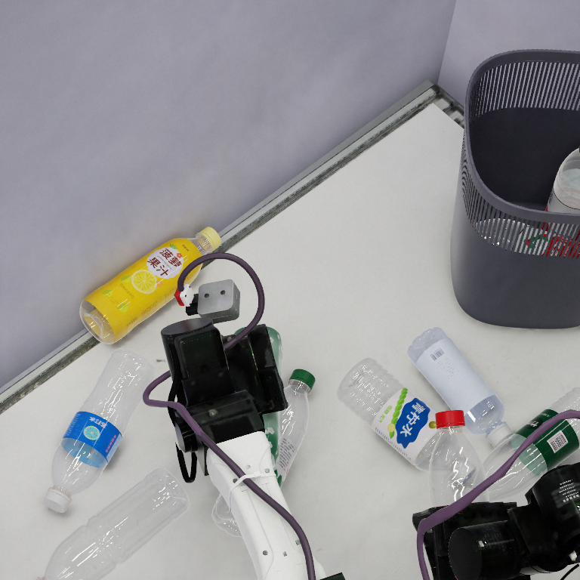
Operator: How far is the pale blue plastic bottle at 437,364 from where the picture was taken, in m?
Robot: I'd estimate 2.03 meters.
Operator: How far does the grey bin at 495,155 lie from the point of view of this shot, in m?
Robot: Around 2.14 meters.
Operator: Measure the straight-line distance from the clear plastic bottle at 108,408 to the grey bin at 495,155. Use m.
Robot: Just about 0.62 meters.
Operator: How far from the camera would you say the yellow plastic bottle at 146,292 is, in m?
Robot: Around 2.05 meters.
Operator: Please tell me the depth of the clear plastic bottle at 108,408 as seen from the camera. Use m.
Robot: Roughly 1.96 meters from the viewpoint.
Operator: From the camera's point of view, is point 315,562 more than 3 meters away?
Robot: nope
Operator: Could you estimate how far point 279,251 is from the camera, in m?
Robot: Maybe 2.17 meters.
